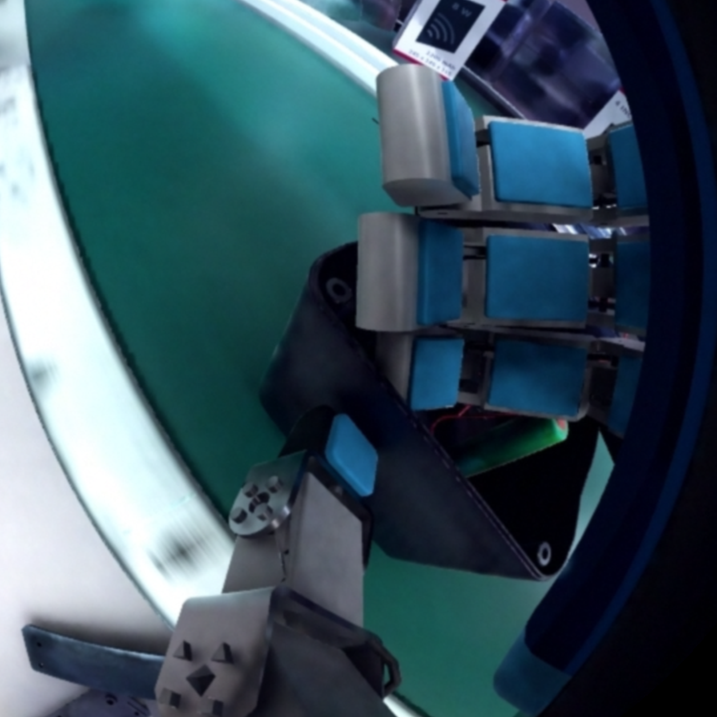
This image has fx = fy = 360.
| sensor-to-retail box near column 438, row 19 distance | 52 cm. |
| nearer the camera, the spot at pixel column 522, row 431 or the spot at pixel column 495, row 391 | The spot at pixel column 495, row 391. |
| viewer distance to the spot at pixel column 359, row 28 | 62 cm. |
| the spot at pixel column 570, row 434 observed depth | 17 cm. |
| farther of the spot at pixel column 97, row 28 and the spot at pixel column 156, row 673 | The spot at pixel column 97, row 28. |
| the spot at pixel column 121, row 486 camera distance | 12 cm. |
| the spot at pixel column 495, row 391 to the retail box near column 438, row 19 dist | 85 cm. |
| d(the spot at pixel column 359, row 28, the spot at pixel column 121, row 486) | 100 cm. |
